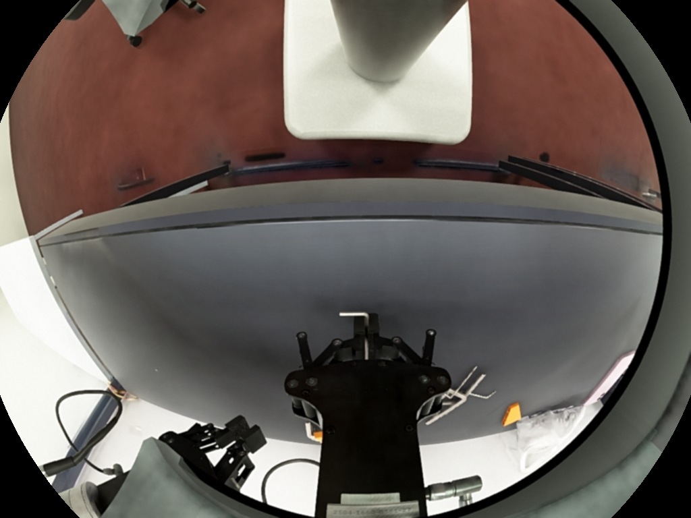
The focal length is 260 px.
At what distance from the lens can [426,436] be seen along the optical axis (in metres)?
0.324

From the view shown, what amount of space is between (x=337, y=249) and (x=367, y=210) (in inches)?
1.39

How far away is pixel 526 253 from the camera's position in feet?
0.561

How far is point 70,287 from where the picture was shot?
9.58 inches

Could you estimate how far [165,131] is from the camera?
79.7 centimetres

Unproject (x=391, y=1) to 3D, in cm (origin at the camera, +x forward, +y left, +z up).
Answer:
(14.1, -4.1, 22.7)

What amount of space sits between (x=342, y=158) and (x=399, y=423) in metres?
0.854

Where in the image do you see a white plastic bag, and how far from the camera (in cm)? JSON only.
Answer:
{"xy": [537, 425], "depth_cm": 27.7}

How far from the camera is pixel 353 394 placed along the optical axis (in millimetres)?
117

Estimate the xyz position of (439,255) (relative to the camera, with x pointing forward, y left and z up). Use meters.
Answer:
(0.178, -0.068, 0.003)

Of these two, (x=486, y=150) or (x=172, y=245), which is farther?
(x=486, y=150)

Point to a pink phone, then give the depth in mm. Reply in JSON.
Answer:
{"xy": [595, 392], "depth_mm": 275}

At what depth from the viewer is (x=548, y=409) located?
301 millimetres

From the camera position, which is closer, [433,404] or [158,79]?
[433,404]

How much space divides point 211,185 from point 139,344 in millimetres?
798

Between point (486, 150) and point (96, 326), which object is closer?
point (96, 326)

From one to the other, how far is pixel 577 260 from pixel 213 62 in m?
1.142

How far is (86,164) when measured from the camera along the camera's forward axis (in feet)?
2.787

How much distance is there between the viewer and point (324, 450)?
0.089m
